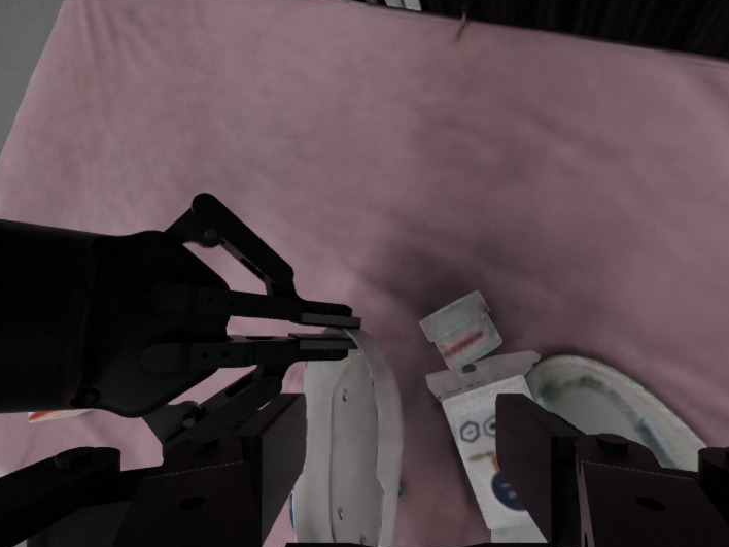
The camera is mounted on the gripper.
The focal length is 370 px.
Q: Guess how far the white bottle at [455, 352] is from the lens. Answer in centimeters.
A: Its depth is about 27.6 centimeters.
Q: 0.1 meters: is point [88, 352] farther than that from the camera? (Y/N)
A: Y
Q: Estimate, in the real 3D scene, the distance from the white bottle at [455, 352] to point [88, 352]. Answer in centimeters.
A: Looks like 21.9 centimeters.
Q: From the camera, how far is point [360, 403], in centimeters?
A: The depth is 23.0 centimeters.
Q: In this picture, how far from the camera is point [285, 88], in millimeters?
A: Depth: 442 millimeters.
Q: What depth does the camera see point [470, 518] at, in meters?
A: Depth: 0.294 meters.
